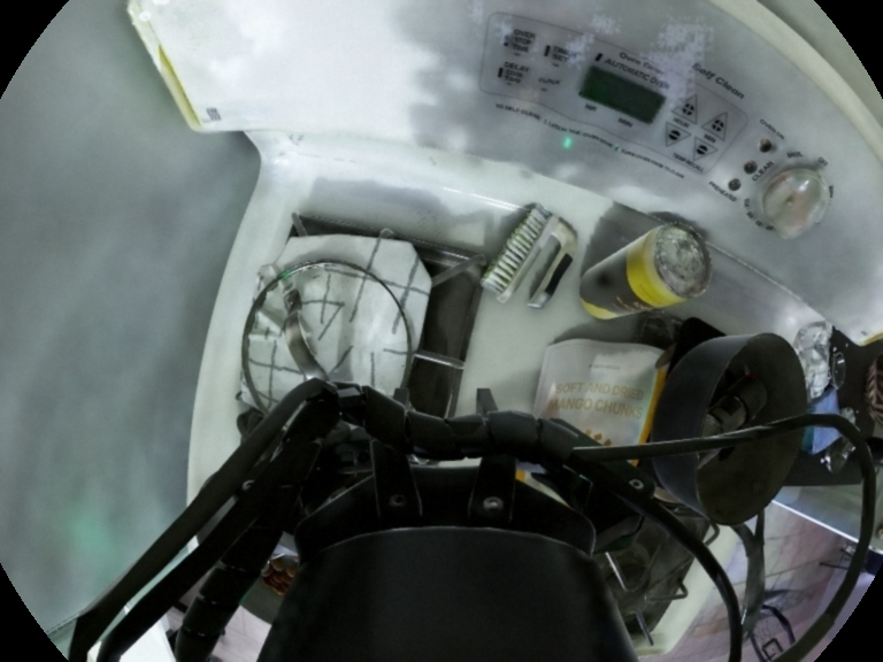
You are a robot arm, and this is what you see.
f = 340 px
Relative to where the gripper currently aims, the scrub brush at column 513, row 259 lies 2.6 inches right and 3.0 inches up.
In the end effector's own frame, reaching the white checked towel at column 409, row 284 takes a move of 1.1 inches left, 2.1 inches up and 4.8 inches forward.
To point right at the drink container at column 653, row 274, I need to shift 5.4 inches right and 2.9 inches up.
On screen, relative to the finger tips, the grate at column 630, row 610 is lower.
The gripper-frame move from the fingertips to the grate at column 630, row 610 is 9.0 inches right, 12.2 inches down and 0.7 inches forward.
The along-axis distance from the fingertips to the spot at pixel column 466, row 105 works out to 0.9 inches.
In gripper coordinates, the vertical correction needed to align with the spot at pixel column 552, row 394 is 2.0 inches down.
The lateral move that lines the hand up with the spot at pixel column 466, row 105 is 0.5 inches right.
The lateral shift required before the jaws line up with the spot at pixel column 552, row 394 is 4.1 inches right.
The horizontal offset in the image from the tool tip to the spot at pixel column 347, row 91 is 2.4 inches left.
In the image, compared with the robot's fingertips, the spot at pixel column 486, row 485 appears lower.
